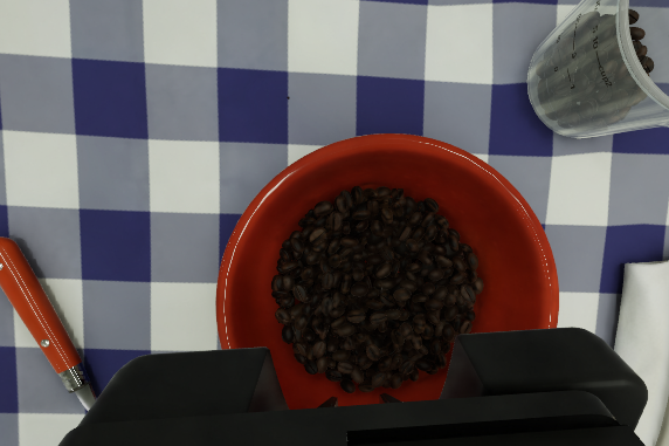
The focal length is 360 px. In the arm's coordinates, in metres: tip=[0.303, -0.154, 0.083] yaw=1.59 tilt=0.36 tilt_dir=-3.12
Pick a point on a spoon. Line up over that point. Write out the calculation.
Spoon: at (47, 333)
Spot straight below the gripper: (354, 349)
Gap right in the picture ≈ -0.178 m
Gap up in the picture ≈ 0.018 m
Picture right, in the arm's axes = (cos(yaw), sin(yaw)) = (cos(1.59), sin(1.59)) = (-0.019, 1.000)
Picture up, in the arm's axes = (-sin(yaw), cos(yaw)) = (-1.000, -0.019)
Move = gap right · picture right + gap up · picture up = -0.178 · (-0.019, 1.000) + 0.018 · (-1.000, -0.019) = (-0.015, -0.178) m
New position = tip + move = (0.303, -0.154) + (-0.015, -0.178) = (0.288, -0.332) m
Length of the move = √((-0.015)² + (-0.178)²) = 0.179 m
Lined up to begin with (within 0.02 m)? 0.179 ≥ 0.02, so no
